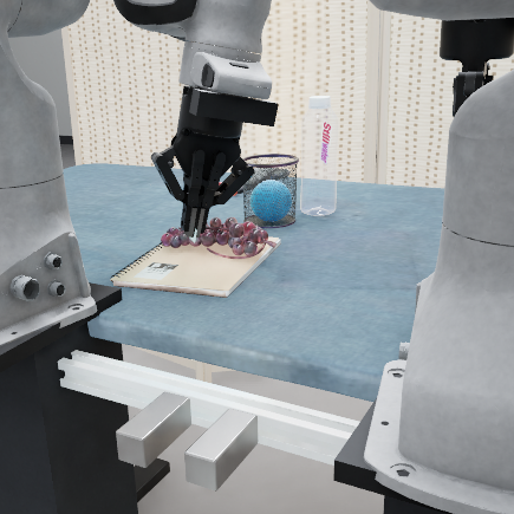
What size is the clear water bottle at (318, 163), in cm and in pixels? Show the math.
True span: about 16.2 cm
Endpoints: (318, 216), (320, 107)
Apparent span = sqrt((320 - 318)^2 + (216 - 107)^2) = 109 px
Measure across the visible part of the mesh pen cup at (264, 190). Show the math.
True span: about 8.1 cm
Endpoints: (243, 190), (296, 190)
Apparent span = 296 - 243 = 53 px
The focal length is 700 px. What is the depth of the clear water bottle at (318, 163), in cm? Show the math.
Depth = focal length * true span / apparent span = 700 * 16.2 / 109 = 104.0 cm
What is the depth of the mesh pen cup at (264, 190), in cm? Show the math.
Depth = focal length * true span / apparent span = 700 * 8.1 / 53 = 107.0 cm
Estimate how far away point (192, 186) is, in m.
0.819
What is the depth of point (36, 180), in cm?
69.9
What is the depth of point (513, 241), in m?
0.449
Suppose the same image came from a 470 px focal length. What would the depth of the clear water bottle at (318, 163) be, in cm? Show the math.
Depth = focal length * true span / apparent span = 470 * 16.2 / 109 = 69.9 cm
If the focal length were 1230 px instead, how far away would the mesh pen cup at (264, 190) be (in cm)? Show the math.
Depth = focal length * true span / apparent span = 1230 * 8.1 / 53 = 188.0 cm
